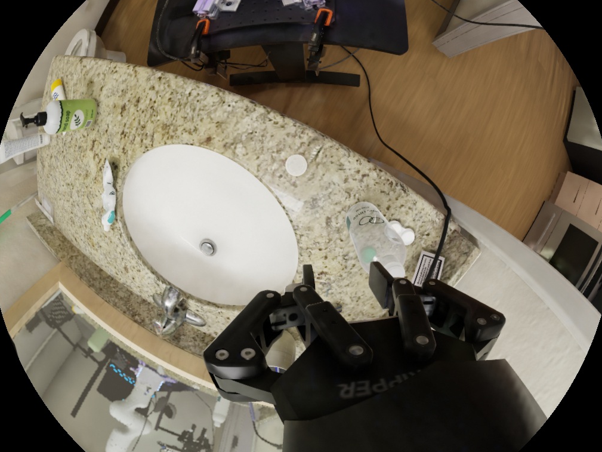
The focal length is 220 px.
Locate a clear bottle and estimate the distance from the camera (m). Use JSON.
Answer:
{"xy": [374, 233], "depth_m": 0.231}

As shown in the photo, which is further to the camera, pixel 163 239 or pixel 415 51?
pixel 415 51

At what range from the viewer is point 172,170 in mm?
430

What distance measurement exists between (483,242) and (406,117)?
3.197 ft

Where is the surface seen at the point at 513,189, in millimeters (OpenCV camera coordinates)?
(1653, -284, 1070)

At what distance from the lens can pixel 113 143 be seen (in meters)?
0.296

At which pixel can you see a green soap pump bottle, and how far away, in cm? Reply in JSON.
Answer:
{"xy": [82, 119], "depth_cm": 23.0}

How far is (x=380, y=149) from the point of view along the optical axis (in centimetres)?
106.2

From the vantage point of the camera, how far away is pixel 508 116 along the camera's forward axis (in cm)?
86.2

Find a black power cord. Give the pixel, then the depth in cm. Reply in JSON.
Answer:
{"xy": [434, 266], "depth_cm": 30.8}

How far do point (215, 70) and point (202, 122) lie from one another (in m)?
0.256

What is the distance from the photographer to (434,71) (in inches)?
33.06

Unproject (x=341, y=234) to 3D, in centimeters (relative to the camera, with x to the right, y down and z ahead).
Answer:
(6.8, 1.4, 35.9)

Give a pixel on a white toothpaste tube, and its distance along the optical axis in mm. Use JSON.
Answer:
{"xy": [109, 212], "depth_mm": 335}

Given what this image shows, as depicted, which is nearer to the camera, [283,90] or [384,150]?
[283,90]

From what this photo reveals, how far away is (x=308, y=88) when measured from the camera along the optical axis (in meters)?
0.948

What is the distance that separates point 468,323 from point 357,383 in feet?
0.207

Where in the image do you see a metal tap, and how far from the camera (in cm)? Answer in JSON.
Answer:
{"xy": [176, 311], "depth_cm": 41.6}

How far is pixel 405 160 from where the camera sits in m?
0.540

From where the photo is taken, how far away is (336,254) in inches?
14.78

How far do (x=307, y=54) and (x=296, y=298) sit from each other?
1196 millimetres

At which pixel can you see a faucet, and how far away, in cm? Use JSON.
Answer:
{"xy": [164, 326], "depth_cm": 37.4}

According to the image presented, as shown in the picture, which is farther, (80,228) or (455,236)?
(80,228)
